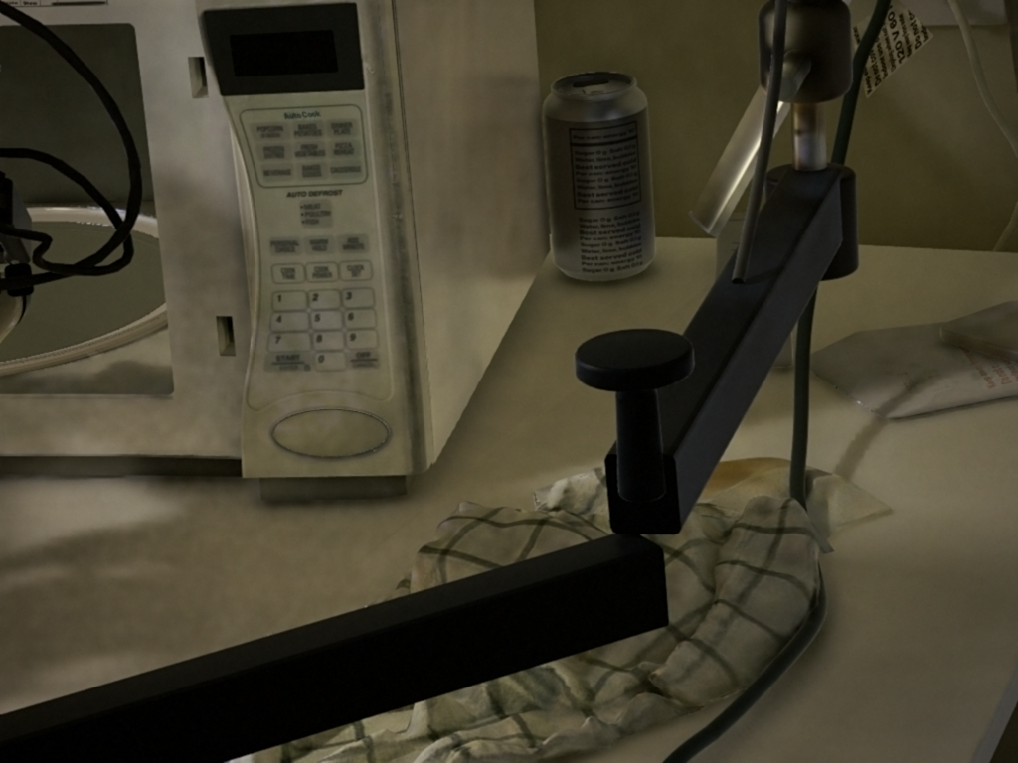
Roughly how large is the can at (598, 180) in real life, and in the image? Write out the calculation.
Physical size ≈ 13.4 cm
Opposite edges: (592, 71), (605, 281)
Size in the image = √((605 − 592)² + (281 − 71)²) = 210 px
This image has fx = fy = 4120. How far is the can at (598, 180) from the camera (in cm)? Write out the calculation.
Depth = focal length × physical size ÷ size in the image = 4120 × 13.4 ÷ 210 = 262.9 cm
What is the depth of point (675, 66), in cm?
265.2
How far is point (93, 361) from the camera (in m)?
2.370
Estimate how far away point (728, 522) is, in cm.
212.4
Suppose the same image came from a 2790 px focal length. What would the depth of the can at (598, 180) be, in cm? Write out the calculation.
Depth = focal length × physical size ÷ size in the image = 2790 × 13.4 ÷ 210 = 178.0 cm
